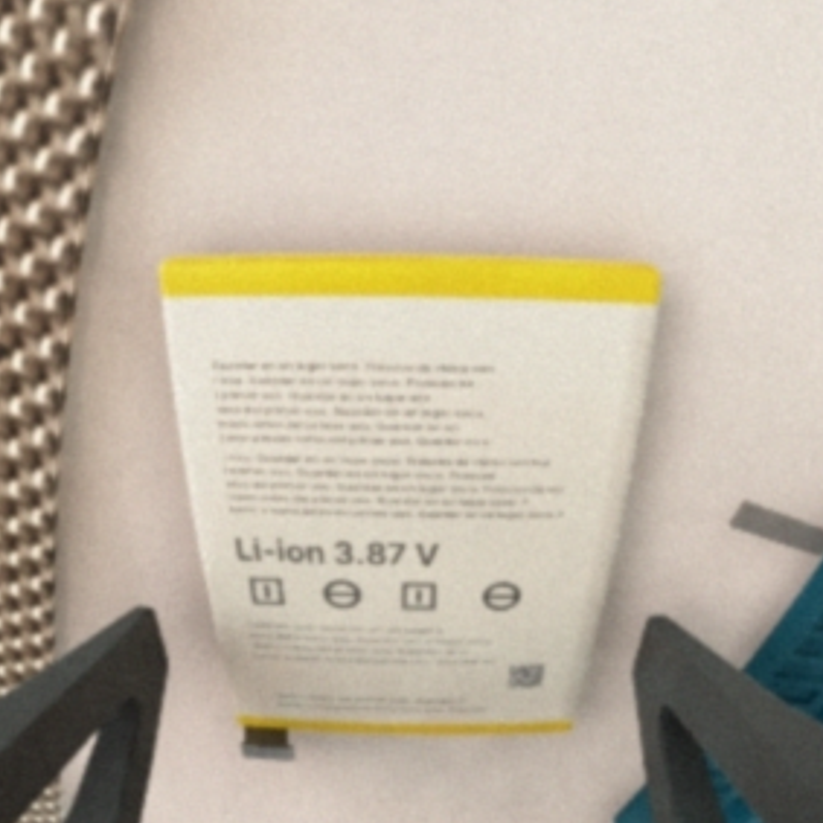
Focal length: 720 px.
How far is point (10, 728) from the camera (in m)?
0.07
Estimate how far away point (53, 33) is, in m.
0.07
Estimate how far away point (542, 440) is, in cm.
9.7
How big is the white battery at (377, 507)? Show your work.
Real size ≈ 6.4 cm
Edge pixels: (191, 507), (625, 507)
Size in the image = 625 - 191 = 434 px
